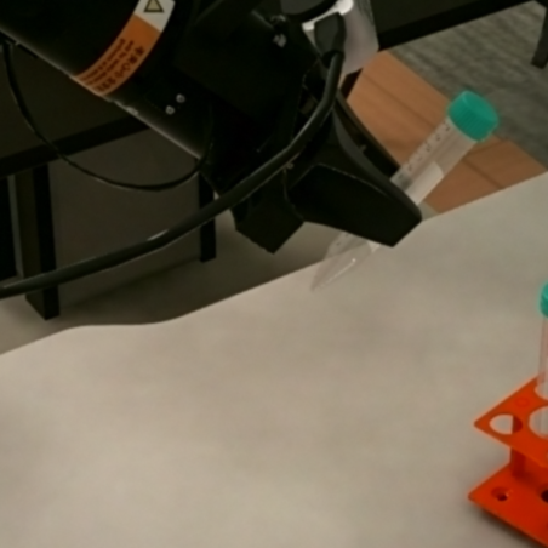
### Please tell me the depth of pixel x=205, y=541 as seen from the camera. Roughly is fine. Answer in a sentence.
I'd say 1.1 m.

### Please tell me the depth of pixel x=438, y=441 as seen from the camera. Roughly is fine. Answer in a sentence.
I'd say 1.2 m.

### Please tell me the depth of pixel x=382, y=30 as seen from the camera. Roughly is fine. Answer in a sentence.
I'd say 1.5 m.

